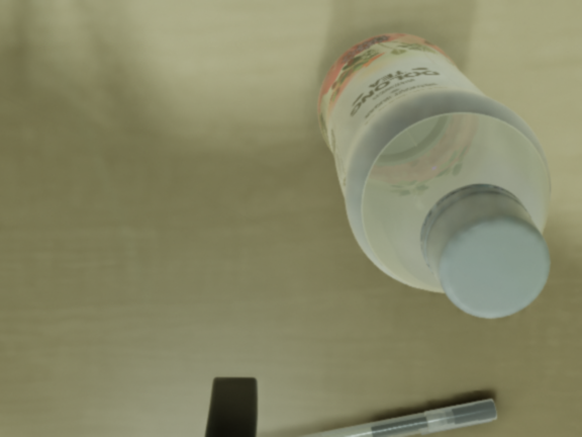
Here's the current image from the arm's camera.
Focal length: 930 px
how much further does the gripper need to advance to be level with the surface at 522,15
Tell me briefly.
0.284 metres or so.
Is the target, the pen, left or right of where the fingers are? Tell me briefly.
right
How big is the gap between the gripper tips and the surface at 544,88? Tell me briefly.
It's 0.305 metres.
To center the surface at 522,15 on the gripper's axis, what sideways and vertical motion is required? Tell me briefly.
Move 0.084 metres to the right and 0.064 metres up to align with the surface at 522,15.
